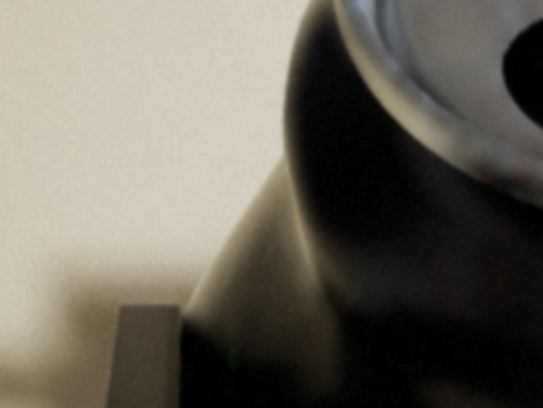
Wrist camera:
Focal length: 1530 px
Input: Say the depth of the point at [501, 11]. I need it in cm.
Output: I'd say 11.7 cm.
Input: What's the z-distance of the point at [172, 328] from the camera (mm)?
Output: Around 153 mm.
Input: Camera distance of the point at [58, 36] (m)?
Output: Roughly 0.270 m from the viewpoint.
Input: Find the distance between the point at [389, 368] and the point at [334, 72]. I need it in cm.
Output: About 2.3 cm apart.
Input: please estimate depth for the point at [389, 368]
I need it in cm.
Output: The point at [389, 368] sits about 11.6 cm away.
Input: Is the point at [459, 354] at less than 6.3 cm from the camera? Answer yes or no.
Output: no
